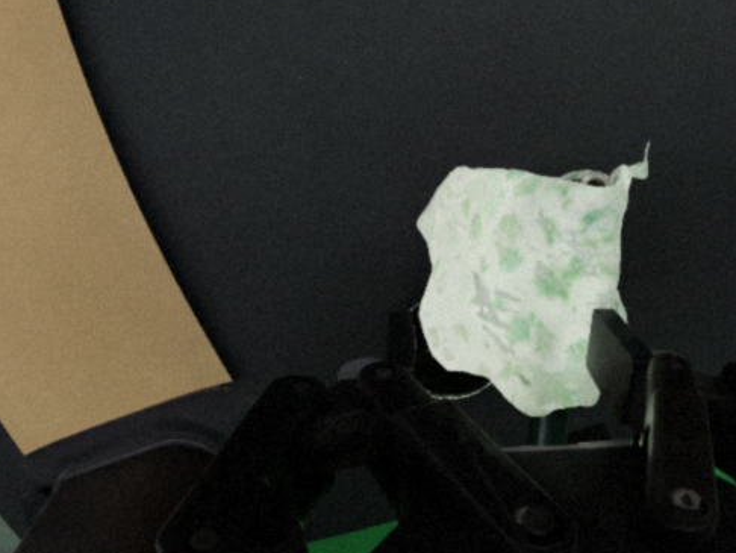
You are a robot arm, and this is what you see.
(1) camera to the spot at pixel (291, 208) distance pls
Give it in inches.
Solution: I'd estimate 15.6 inches.
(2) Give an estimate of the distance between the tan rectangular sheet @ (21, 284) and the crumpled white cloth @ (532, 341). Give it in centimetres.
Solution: Estimated: 45.0 centimetres.
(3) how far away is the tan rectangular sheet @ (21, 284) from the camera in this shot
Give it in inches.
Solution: I'd say 16.9 inches.
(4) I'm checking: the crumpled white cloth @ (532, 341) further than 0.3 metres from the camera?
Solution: No
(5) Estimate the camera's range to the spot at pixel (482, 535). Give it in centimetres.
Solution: About 7.0 centimetres from the camera.
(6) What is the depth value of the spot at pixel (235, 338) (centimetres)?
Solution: Its depth is about 43.5 centimetres.
